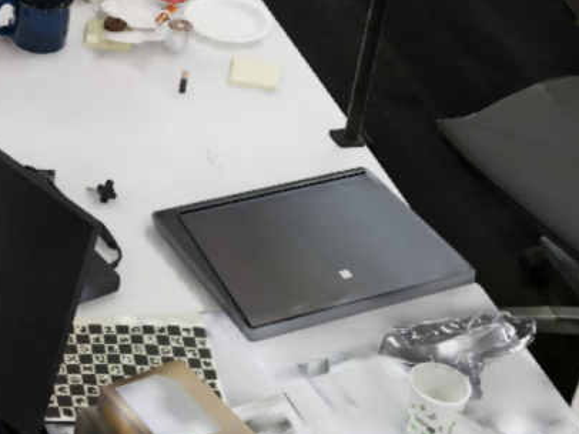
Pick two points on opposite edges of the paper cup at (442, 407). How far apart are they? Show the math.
Real size ≈ 7.5 cm
Edges: (408, 406), (463, 409)
Size in the image = √((463 − 408)² + (409 − 406)²) = 55 px
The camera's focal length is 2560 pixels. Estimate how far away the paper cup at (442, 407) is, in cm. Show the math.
Distance from the camera = focal length × real size / size in the image = 2560 × 7.5 / 55 = 349.1 cm
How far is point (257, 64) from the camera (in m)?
4.259
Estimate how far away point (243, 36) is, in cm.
434.0
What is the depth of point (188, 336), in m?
3.646
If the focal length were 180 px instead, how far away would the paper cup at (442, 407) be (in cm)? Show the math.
Distance from the camera = focal length × real size / size in the image = 180 × 7.5 / 55 = 24.5 cm
